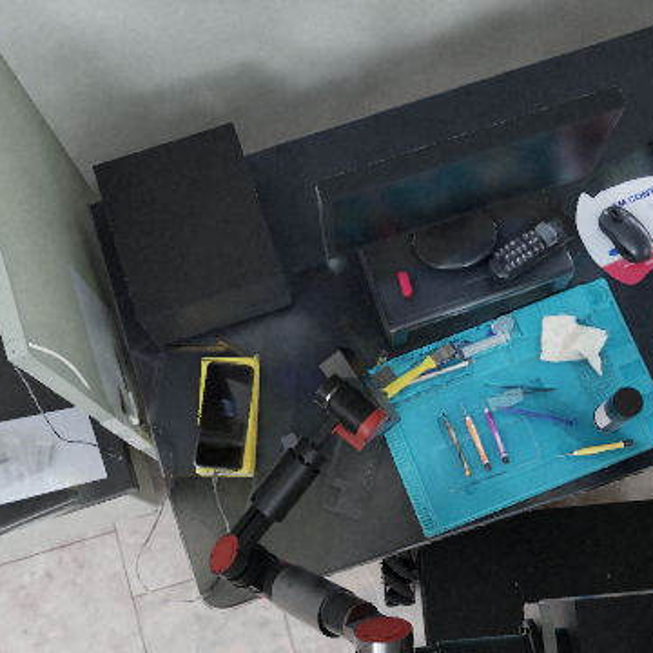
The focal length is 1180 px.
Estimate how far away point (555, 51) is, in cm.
261.3
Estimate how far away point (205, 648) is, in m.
2.64
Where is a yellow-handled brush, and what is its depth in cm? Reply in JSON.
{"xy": [430, 358], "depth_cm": 203.2}
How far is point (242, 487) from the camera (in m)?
2.01
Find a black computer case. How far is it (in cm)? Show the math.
Position in the image: (213, 265)
Edge pixels: (161, 143), (220, 328)
Apparent size = √((220 − 161)² + (328 − 143)²) = 194 px
Real size ≈ 33.1 cm
Distance from the camera = focal length × real size / apparent size = 1180 × 33.1 / 194 = 201.3 cm
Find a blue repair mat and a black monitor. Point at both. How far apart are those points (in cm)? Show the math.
Blue repair mat: at (445, 506), depth ≈ 199.2 cm
Black monitor: at (445, 233), depth ≈ 198.5 cm
Offset across the image ≈ 46.3 cm
Depth offset = 199.2 − 198.5 = 0.7 cm
Distance = √(offset across the image² + depth offset²) = √(46.3² + 0.7²) = 46.3 cm
